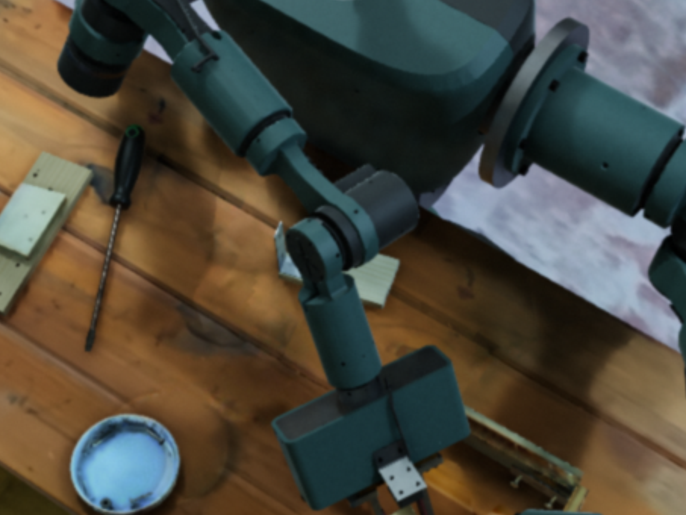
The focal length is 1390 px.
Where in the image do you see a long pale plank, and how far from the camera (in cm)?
(3, 285), 136.6 cm

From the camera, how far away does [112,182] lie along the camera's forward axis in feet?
4.71

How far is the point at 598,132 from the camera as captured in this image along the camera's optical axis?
1.21 metres

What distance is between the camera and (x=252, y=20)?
49.76 inches

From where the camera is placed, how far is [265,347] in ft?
4.41

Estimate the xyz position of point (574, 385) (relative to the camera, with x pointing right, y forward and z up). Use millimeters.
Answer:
(220, 1320, -122)

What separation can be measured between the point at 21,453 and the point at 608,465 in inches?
21.39

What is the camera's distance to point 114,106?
148.2 cm

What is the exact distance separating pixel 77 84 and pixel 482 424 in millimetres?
467

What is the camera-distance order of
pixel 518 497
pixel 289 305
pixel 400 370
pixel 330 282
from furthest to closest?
pixel 289 305 > pixel 518 497 > pixel 400 370 > pixel 330 282

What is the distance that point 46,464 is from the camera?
4.223ft

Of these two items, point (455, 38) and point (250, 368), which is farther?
point (250, 368)

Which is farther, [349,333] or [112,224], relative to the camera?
[112,224]

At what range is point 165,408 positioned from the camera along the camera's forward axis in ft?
4.31

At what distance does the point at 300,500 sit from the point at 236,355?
0.16m

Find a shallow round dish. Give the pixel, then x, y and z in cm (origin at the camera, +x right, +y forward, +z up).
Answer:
(147, 462), at (-18.0, 128.4, -18.9)

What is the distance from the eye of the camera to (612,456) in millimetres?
1285

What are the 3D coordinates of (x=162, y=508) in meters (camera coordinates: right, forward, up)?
(-0.164, 1.265, -0.228)

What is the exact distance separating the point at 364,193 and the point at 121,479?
0.38 meters
